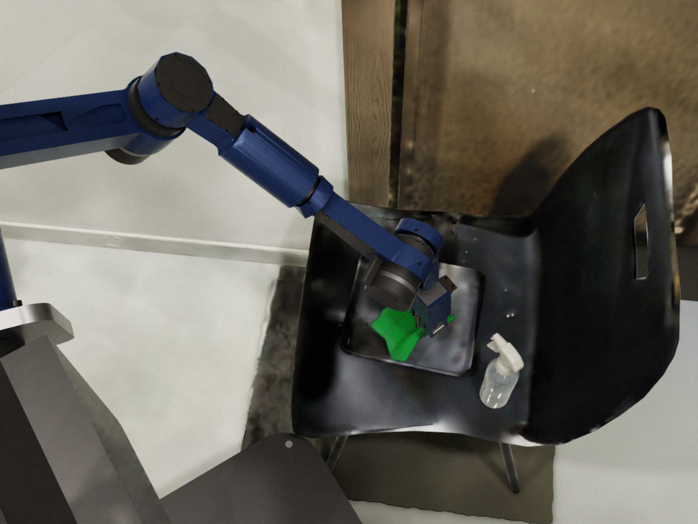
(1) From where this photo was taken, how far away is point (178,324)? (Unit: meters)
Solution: 2.11 meters.
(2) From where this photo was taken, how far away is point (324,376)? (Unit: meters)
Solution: 1.56 meters.
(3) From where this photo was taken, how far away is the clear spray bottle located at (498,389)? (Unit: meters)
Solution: 1.45 meters.
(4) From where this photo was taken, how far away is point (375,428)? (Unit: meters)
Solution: 1.52 meters.
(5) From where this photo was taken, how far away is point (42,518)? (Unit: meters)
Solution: 0.51 meters.
